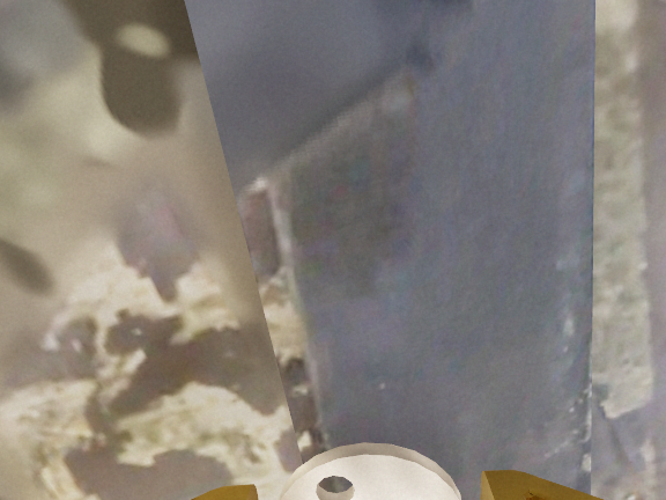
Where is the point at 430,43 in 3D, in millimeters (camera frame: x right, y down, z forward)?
(10, -21, 73)

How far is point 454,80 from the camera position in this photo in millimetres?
75

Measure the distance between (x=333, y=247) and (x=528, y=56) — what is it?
3.1cm

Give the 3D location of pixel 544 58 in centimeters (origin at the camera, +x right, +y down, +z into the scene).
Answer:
(2.2, -2.0, 7.4)

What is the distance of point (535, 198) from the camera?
0.268 ft

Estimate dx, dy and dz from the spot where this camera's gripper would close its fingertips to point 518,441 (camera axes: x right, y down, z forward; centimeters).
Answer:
(2.1, -0.6, 0.5)

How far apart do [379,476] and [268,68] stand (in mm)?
51

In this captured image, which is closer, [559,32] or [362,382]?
[559,32]

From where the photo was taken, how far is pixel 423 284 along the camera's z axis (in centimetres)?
8.7

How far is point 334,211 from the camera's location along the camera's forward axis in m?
0.082

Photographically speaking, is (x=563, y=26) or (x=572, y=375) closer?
(x=563, y=26)

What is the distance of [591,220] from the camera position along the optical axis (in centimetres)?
8.3

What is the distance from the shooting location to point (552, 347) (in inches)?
3.62

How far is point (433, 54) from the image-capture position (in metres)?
0.074

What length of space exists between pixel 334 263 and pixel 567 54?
3.5 centimetres

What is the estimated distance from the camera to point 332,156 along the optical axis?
3.10 inches

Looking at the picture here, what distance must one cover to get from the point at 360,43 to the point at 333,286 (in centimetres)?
2.9

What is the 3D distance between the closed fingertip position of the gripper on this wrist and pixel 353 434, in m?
0.009

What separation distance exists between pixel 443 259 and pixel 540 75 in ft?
0.079

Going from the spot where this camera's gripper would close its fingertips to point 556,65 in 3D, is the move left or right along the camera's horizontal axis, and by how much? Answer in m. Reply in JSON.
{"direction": "right", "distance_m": 0.019}

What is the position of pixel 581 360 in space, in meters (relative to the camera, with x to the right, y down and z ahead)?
(0.033, 0.015, 0.093)

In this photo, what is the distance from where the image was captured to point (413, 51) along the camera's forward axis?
74mm

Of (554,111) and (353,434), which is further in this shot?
(353,434)
